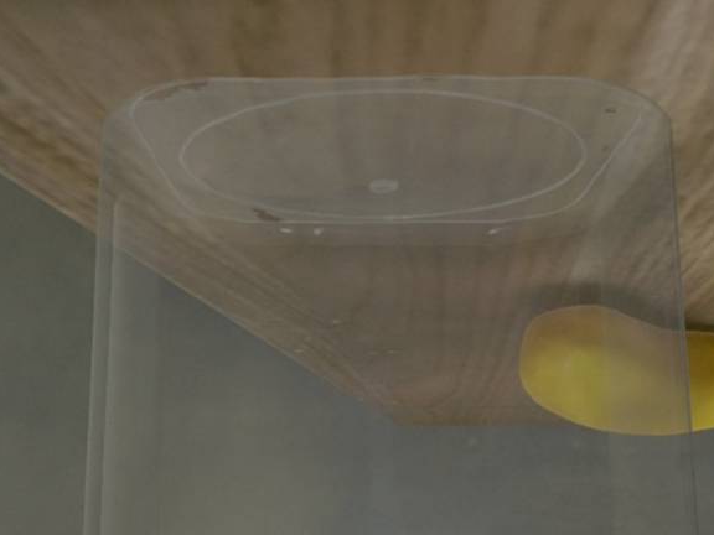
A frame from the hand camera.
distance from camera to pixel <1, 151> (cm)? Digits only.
17.0
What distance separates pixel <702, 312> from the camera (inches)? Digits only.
13.1
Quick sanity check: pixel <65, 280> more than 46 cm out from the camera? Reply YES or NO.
YES.
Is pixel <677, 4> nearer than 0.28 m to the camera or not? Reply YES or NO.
YES.
